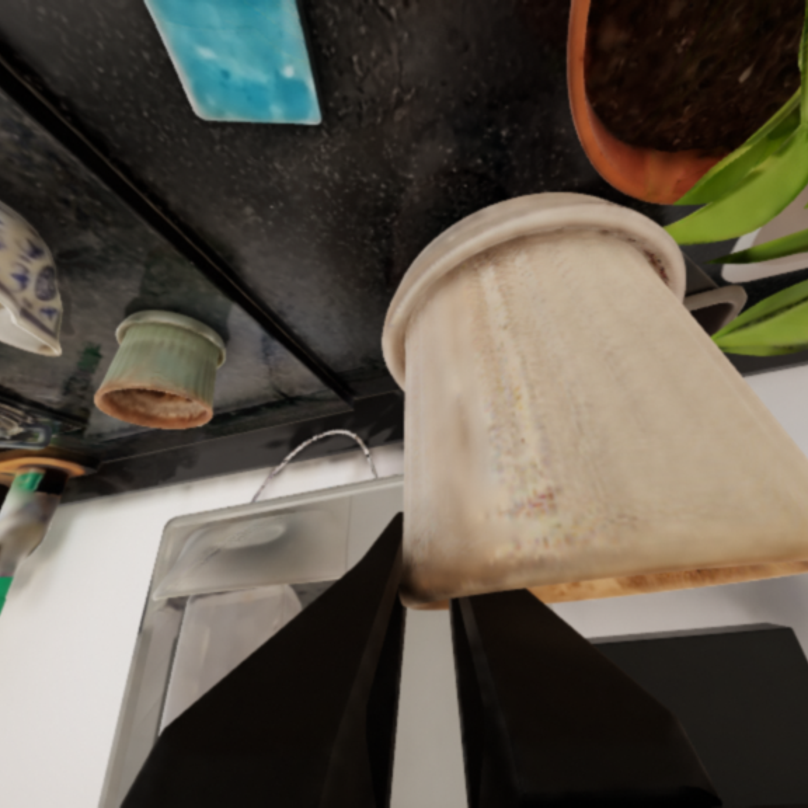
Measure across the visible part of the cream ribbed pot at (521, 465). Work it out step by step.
True size ≈ 12.1 cm
Edges: (605, 200), (643, 594)
Size in pixels = sqrt((643 - 605)^2 + (594 - 200)^2) = 396 px
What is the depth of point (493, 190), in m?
0.324
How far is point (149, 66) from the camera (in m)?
0.228
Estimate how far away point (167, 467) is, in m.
0.677
